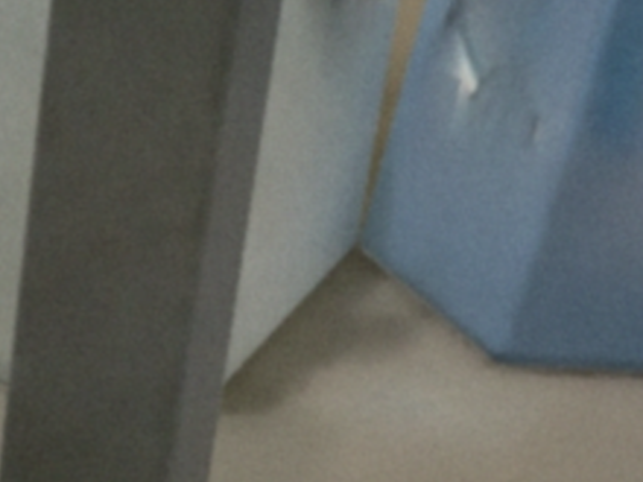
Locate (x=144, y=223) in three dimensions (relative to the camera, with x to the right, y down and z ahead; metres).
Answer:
(-0.069, -0.007, 0.544)

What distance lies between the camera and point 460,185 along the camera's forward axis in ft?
4.55

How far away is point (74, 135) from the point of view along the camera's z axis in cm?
54.9

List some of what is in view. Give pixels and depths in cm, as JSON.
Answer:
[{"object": "blue bin", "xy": [545, 127], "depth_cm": 124.8}]

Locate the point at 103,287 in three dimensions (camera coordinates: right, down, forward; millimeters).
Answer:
(-87, 19, 556)

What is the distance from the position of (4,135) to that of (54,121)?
1.530 feet

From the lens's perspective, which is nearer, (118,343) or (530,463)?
(118,343)

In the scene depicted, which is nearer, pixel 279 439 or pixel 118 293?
pixel 118 293

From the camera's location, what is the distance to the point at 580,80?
3.984ft

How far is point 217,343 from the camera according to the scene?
1.896ft

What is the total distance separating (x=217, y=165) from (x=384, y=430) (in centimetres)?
58.2

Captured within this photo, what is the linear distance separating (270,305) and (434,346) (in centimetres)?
17.8

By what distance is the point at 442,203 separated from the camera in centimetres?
141.8

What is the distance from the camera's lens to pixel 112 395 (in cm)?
56.3

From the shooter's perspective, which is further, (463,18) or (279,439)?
(463,18)

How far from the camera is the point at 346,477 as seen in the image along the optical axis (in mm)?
981

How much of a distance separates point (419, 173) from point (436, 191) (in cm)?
5.4

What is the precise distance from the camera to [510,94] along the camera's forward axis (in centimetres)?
132.0
